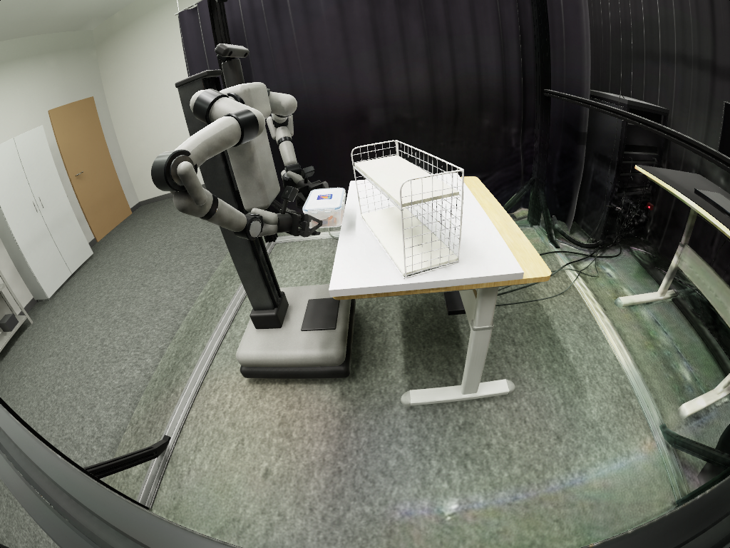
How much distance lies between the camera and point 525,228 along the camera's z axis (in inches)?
81.86

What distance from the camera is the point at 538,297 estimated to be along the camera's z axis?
4.905ft

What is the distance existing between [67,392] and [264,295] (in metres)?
1.61

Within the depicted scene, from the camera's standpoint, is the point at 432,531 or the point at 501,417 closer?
the point at 432,531

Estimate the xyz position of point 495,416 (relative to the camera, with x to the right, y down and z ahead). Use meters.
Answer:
(0.490, 0.533, 1.025)

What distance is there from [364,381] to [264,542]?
2.484ft

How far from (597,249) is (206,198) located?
2.20 m

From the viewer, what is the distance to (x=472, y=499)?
0.79 metres

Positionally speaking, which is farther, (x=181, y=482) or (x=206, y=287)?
(x=206, y=287)

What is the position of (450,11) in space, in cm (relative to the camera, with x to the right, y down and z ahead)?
(57.9, -177.1, 154.2)

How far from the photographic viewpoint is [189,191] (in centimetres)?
56.5

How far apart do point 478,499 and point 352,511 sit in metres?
0.41

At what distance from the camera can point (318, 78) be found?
6.192 feet

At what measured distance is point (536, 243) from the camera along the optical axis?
190.6cm

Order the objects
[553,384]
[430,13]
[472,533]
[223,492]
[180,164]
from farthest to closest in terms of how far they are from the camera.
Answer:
[430,13] > [553,384] > [223,492] > [472,533] > [180,164]

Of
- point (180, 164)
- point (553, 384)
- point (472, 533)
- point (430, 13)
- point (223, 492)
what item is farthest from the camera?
point (430, 13)

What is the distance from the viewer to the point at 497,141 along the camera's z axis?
6.504 feet

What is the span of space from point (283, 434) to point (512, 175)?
87.91 inches

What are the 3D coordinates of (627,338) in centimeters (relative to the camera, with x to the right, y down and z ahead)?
(129.7, 31.9, 114.8)

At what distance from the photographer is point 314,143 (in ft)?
7.24

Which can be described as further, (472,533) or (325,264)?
(325,264)

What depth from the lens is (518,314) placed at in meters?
1.43

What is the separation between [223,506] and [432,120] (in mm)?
2457
